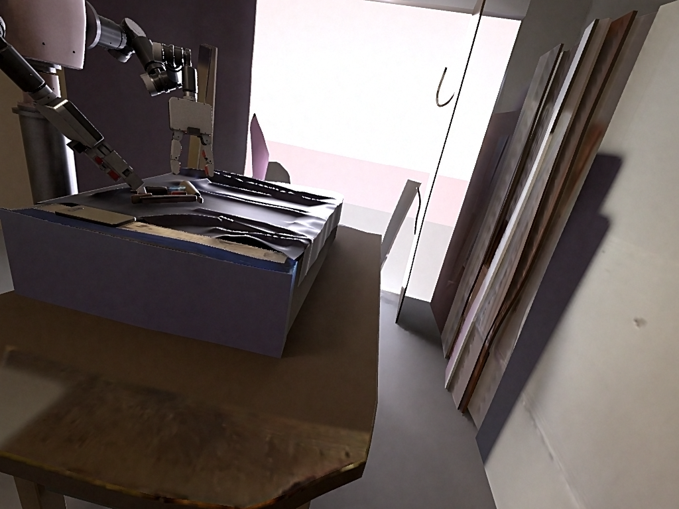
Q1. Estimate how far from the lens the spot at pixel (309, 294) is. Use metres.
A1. roughly 1.171 m

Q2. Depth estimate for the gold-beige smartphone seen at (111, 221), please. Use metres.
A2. roughly 0.825 m

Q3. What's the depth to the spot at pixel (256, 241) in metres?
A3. roughly 0.955 m

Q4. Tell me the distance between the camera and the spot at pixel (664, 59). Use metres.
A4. roughly 1.091 m

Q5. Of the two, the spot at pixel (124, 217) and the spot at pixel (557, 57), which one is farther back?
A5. the spot at pixel (557, 57)

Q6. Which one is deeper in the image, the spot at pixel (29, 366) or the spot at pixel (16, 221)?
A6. the spot at pixel (16, 221)

